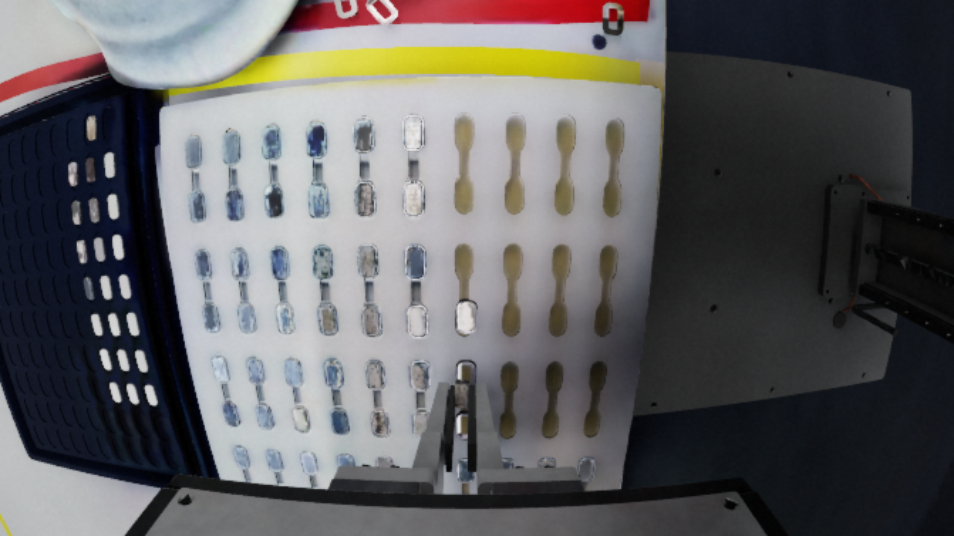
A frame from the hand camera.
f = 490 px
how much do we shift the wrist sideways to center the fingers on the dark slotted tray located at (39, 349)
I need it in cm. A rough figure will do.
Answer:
left 28
